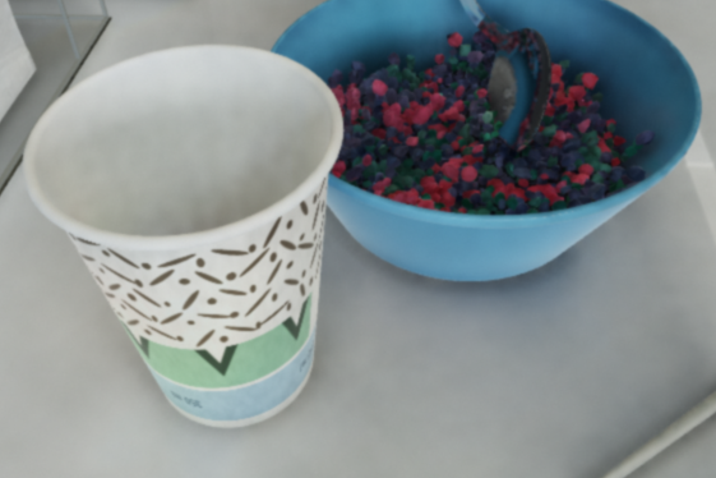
The patterned paper cup near column 193, row 188 is roughly 0.081 m across.
As the crow flies, the pale long stick near column 682, row 428 to the patterned paper cup near column 193, row 188 is 0.192 m.
In this image, the depth of the pale long stick near column 682, row 428 is roughly 0.241 m.
Measured from the camera, the patterned paper cup near column 193, row 188 is 0.258 m away.
